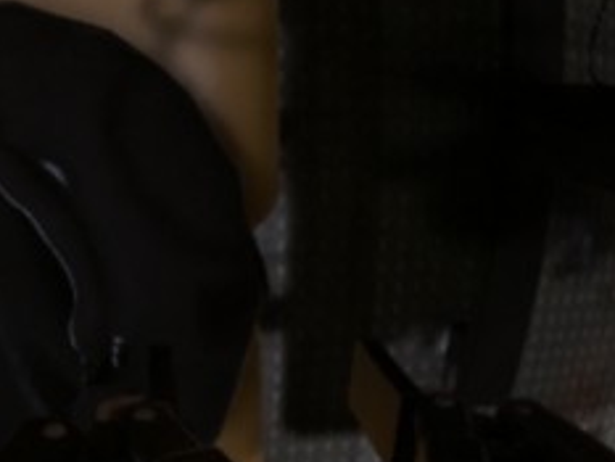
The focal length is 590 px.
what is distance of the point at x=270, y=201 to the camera 23.5 centimetres
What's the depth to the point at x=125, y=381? 19.8 centimetres
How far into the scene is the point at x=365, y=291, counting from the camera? 73.4 centimetres
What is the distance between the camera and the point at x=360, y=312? 73.9 centimetres
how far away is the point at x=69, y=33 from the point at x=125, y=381 12.3 centimetres
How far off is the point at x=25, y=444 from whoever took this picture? 9.6 centimetres
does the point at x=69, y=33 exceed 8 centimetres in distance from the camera Yes
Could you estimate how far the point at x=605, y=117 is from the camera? 46.7 centimetres
